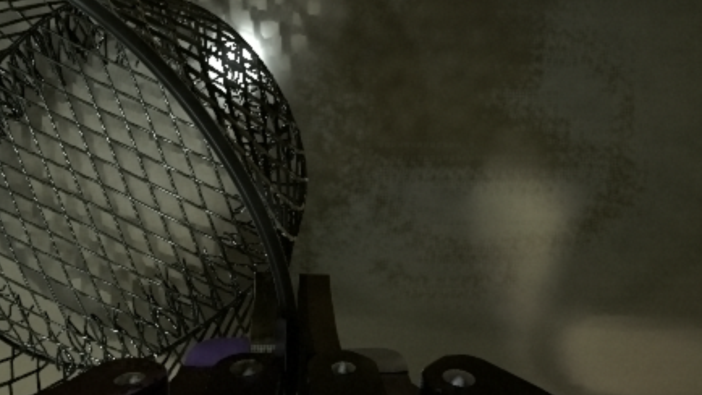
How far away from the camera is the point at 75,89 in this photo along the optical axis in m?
0.309

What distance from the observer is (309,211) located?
0.314 metres

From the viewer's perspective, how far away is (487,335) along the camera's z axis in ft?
1.056

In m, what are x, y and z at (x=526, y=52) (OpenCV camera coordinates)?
(0.057, -0.047, 0.286)

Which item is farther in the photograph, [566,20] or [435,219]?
[435,219]

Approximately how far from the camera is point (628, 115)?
289mm

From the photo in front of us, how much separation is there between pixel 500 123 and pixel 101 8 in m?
0.172

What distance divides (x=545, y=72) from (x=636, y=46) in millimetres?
28

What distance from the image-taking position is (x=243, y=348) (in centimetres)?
16.2

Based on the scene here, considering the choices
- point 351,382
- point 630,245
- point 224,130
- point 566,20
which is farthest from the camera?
point 630,245

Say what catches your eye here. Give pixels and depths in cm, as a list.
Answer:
- black mesh basket (275, 248): 16.2 cm

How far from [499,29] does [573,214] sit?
69mm

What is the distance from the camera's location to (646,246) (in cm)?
30.3

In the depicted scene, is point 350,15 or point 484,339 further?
point 484,339

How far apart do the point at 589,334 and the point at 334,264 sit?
0.095m

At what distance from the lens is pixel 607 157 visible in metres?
0.294

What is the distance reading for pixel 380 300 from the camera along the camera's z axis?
32.2cm

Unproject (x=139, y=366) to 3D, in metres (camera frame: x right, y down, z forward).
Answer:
(-0.036, 0.029, 0.142)
